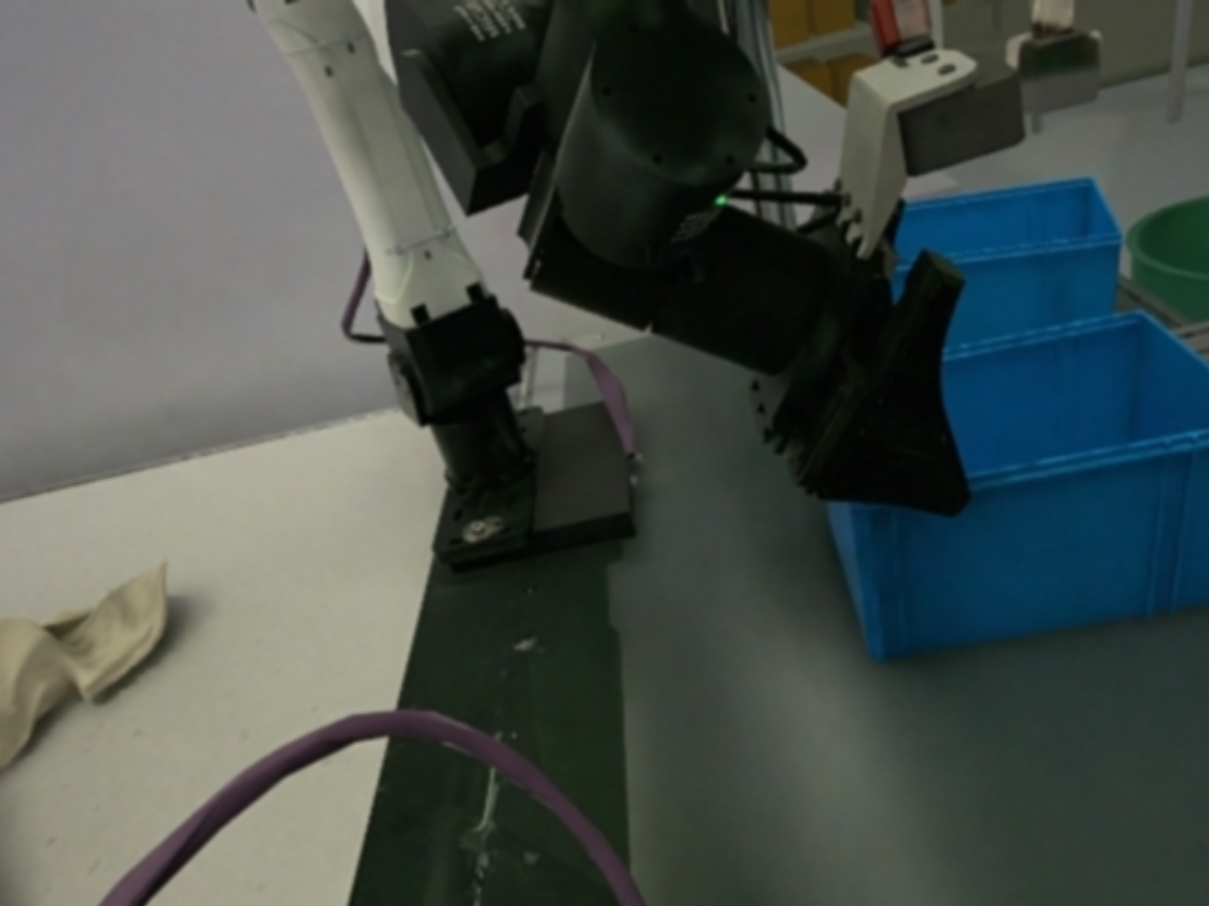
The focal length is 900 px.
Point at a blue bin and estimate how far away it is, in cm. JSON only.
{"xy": [1114, 490], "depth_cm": 42.6}
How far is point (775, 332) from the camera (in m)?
0.346
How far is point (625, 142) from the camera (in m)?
0.258
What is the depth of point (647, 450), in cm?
72.5
